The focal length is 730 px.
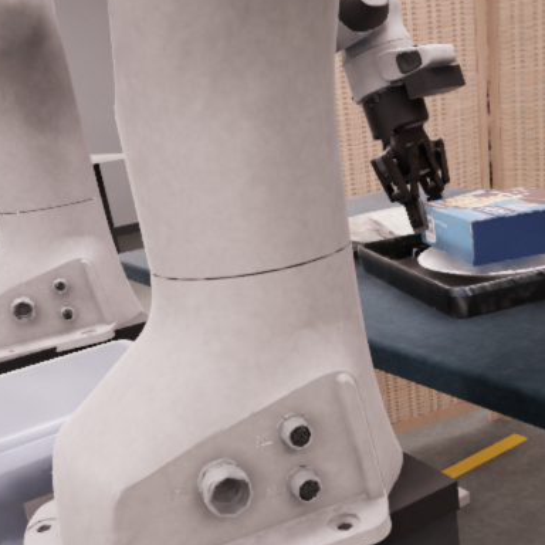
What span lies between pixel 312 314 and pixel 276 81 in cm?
11.0

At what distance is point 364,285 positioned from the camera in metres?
0.887

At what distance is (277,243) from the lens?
352 millimetres

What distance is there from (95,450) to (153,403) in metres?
0.036

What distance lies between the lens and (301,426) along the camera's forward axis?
0.354 metres

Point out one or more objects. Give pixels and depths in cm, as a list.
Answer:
- blue snack box (524, 220): 77.1 cm

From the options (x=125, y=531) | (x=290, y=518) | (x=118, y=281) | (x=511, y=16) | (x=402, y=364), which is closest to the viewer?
(x=125, y=531)

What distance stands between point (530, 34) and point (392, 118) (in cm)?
98.4

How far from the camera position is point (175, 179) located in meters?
0.349

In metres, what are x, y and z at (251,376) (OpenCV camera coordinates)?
(-0.010, 0.051, 0.354)

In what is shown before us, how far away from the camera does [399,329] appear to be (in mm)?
706

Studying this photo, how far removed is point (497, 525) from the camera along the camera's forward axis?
4.984ft

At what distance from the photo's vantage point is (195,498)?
0.347m

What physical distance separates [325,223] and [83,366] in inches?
14.28

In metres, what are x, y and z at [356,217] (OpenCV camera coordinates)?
(0.138, -0.087, 1.196)

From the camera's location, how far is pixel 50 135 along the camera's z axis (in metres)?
0.783

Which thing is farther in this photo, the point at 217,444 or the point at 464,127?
the point at 464,127

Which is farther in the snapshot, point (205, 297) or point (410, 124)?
point (410, 124)
